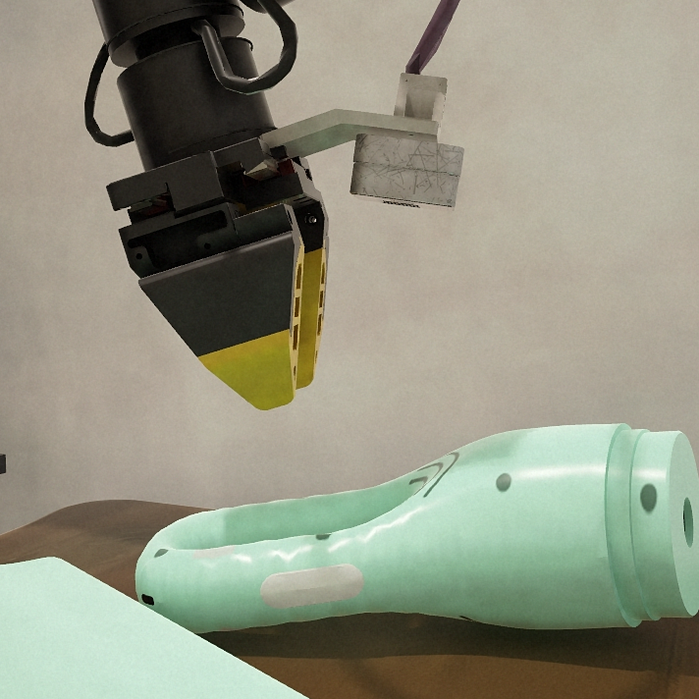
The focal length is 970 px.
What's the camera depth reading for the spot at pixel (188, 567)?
About 35.0 cm

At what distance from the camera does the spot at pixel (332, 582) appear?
About 34.2 cm

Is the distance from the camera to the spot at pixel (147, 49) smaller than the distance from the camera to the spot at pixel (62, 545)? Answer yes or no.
Yes

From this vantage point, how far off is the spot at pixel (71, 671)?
About 23.9 cm

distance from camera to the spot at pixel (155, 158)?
About 38.3 cm

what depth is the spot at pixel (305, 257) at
About 43.2 cm

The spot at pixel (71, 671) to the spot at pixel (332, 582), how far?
About 12.1 cm

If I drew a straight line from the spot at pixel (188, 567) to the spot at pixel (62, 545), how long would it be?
About 16.0 cm

